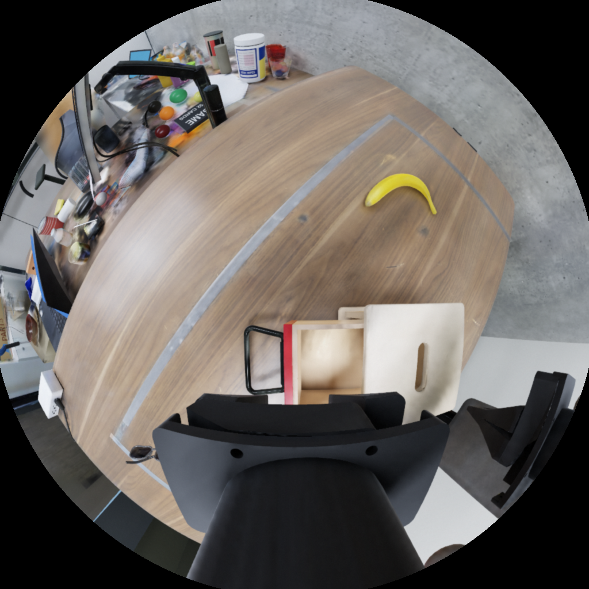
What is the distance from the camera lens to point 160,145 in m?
0.373

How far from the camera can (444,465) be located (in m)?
0.241

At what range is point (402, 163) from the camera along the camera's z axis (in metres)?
0.345

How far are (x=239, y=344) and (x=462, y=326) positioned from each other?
316 mm

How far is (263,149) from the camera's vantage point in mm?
328

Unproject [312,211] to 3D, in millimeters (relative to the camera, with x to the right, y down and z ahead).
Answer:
(30, -135, 323)

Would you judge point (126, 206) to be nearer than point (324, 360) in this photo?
No

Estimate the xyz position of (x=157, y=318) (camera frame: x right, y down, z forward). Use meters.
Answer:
(-0.227, 0.040, 0.295)

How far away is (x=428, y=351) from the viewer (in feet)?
0.667

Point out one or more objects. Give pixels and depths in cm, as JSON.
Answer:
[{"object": "black laptop", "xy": [60, 306], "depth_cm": 29.6}, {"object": "pale blue-grey cloth", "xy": [128, 176], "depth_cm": 42.3}, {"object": "white wipes canister", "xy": [251, 67], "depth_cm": 41.7}, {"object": "jar", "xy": [81, 257], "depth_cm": 38.2}, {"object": "banana", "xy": [390, 184], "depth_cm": 31.1}, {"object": "black card box", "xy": [191, 122], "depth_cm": 45.1}]

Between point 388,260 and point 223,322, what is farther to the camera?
point 388,260

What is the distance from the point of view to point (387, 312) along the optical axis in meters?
0.202

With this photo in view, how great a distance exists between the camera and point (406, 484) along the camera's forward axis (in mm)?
46

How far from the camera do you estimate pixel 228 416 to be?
0.066 metres

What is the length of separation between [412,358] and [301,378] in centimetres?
16.5

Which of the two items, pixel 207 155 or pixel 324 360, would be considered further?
pixel 207 155

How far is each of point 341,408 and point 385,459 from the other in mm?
28

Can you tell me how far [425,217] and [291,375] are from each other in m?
0.375
